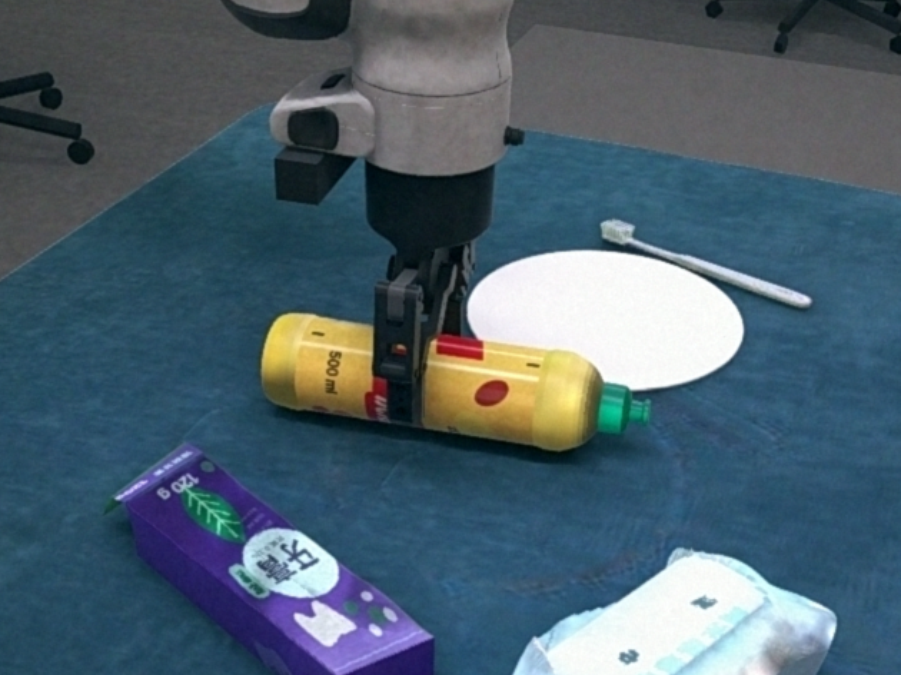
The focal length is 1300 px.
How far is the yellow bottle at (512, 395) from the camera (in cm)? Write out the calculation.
Real span ≈ 5.9 cm
Opposite edges: (506, 440), (519, 346)
Span in the image = √((519 - 506)² + (440 - 346)²) = 95 px
Depth = focal length · real span / span in the image = 1300 · 5.9 / 95 = 80.7 cm
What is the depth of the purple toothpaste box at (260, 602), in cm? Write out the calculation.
Real span ≈ 6.3 cm
Opposite edges: (231, 636), (313, 541)
Span in the image = √((313 - 231)² + (636 - 541)²) = 125 px
Depth = focal length · real span / span in the image = 1300 · 6.3 / 125 = 65.5 cm
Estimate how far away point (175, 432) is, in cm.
83.0
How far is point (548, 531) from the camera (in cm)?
76.0
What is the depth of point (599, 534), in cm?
75.9
